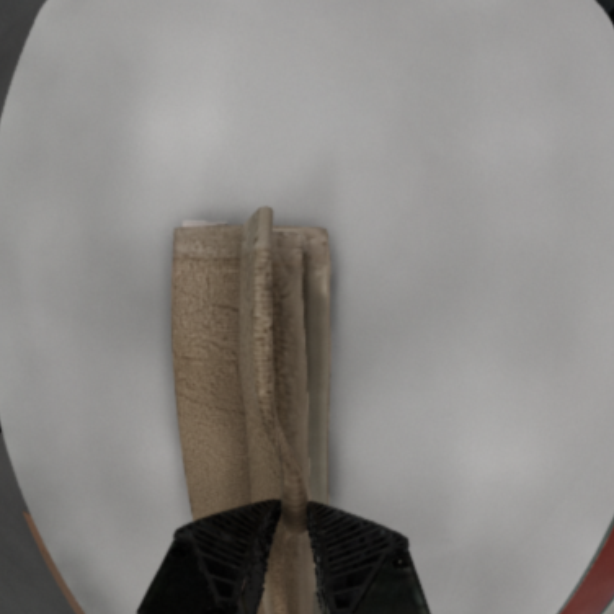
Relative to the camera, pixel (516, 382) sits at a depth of 18 centimeters.
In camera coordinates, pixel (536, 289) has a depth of 18 centimeters.
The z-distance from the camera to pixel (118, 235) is 18 centimeters.
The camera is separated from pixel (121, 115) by 17 centimeters.
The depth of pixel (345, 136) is 17 centimeters.
